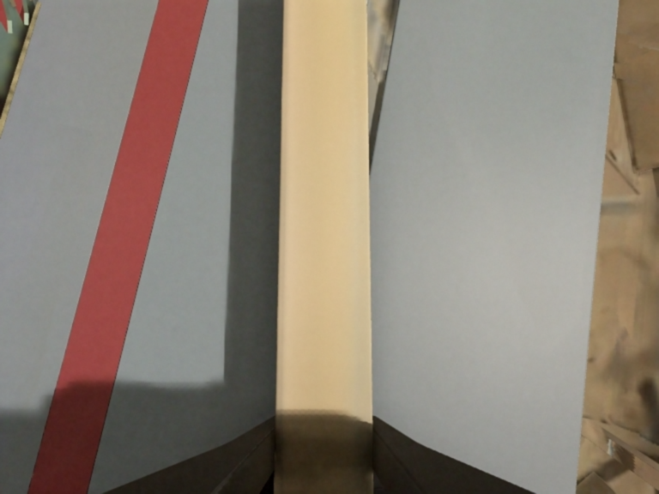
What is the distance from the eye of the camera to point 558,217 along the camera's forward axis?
0.474 ft

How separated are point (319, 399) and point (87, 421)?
96 mm

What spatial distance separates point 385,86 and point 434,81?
19 mm

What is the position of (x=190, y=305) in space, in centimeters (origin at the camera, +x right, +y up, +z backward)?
(-5.1, -2.1, -14.0)

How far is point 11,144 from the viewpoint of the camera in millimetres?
147

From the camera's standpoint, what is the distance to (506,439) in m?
0.134

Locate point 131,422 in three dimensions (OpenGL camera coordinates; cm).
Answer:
(-6.9, -6.1, -13.4)

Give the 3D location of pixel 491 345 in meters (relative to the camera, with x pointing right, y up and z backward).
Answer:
(0.058, -0.035, -0.138)

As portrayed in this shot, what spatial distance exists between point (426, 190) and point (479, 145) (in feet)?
0.091

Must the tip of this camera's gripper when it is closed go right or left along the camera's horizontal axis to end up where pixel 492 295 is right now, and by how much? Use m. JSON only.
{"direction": "right", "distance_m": 0.061}

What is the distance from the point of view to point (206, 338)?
0.453 feet

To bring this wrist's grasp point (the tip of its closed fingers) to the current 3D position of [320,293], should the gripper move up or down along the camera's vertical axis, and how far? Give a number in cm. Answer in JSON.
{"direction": "up", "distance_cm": 4.3}

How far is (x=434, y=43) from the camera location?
0.154 meters

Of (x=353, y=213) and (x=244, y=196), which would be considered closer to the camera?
(x=353, y=213)

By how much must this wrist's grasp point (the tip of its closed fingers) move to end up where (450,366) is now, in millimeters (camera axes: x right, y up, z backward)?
(45, 12, -28)

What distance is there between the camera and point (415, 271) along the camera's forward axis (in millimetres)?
142

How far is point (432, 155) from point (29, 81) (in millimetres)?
160

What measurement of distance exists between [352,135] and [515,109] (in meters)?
0.087

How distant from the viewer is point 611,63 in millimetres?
153

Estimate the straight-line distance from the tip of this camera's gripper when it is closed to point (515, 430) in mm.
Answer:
72

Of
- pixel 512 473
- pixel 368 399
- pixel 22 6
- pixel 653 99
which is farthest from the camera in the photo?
pixel 653 99

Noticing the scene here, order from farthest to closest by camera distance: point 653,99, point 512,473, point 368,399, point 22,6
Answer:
point 653,99
point 22,6
point 512,473
point 368,399

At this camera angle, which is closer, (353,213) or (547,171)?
(353,213)

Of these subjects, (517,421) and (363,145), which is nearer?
(363,145)

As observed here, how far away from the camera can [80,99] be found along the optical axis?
149 millimetres

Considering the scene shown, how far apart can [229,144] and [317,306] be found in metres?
0.084

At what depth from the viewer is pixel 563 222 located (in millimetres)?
144
